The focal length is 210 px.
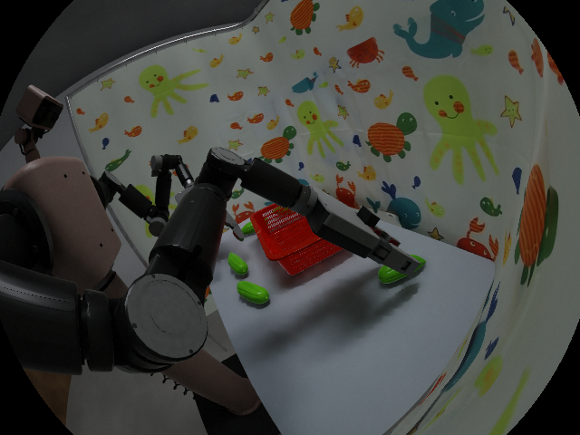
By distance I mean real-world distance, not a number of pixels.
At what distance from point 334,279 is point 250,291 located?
8.73 inches

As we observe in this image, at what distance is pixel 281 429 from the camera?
23.5 cm

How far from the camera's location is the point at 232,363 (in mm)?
850

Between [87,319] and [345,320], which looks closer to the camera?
[87,319]

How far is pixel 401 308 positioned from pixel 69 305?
51.0cm

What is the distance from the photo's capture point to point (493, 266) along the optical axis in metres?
0.33

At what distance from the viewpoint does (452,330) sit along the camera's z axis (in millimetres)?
281

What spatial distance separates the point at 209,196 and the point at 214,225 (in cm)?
4.7

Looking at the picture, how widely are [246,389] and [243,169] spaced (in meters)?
0.82

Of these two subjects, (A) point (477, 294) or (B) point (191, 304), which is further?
(A) point (477, 294)

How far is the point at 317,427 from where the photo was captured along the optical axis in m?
0.23

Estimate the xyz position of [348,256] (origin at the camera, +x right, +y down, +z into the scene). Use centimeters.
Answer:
(16.8, 11.1, 58.6)

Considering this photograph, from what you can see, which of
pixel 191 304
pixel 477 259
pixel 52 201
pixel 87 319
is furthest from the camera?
pixel 477 259

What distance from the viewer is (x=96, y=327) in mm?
93

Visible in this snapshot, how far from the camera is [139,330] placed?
0.10 metres

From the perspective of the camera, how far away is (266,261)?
694 mm

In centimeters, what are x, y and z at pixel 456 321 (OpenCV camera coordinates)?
(32.9, 20.5, 29.1)
